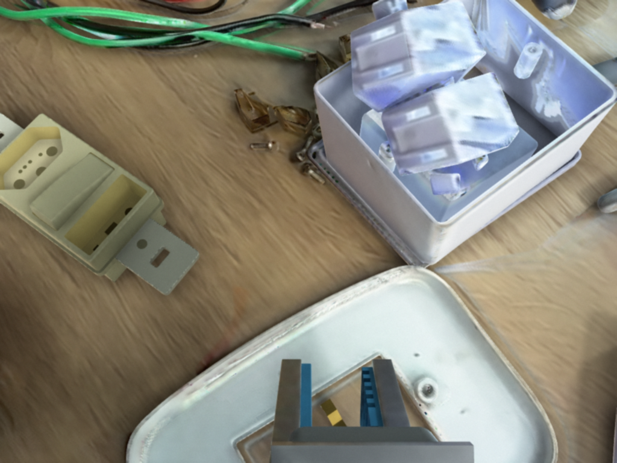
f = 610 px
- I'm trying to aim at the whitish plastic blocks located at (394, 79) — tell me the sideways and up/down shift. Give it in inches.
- Lining the jaws up with the whitish plastic blocks located at (394, 79) requires a translation of 0.7 inches to the right and 3.6 inches up.
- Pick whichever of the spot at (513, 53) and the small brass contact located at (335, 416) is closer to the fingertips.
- Comparing distances from the fingertips to the spot at (513, 53) and to the small brass contact located at (335, 416), the shorter one belongs to the small brass contact located at (335, 416).
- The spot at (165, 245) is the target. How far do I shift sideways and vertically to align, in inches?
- The gripper is lined up with the spot at (165, 245) once it moves 2.3 inches to the left and 1.3 inches up.
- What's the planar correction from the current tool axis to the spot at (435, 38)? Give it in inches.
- The alignment correction needed for the spot at (435, 38) in gripper coordinates is 1.2 inches to the right and 4.0 inches up.
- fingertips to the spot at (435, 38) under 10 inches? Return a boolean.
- True
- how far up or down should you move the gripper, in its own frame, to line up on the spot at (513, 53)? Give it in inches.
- The up/down move of the end effector in its own frame that lines it up with the spot at (513, 53) is 3.7 inches up.
